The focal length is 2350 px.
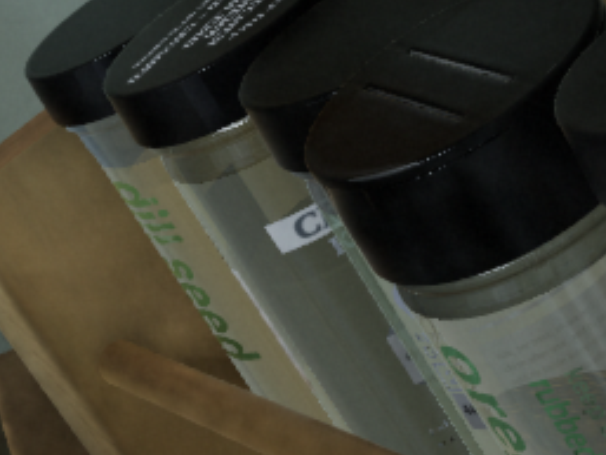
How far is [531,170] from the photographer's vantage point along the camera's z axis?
1.051 feet

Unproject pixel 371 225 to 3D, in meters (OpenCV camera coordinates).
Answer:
(0.010, 0.000, 0.332)

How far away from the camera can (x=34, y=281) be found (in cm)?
49.7

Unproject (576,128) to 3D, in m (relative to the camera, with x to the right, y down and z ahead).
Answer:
(0.035, -0.013, 0.299)

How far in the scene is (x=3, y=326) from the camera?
501 millimetres

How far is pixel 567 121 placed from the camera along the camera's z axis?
303mm

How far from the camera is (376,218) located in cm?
33.1

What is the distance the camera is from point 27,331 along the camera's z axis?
0.499m

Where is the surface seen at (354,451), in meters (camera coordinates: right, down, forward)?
(0.009, 0.038, 0.403)

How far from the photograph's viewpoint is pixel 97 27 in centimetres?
47.3

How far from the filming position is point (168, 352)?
51.3cm

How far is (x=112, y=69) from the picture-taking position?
437mm
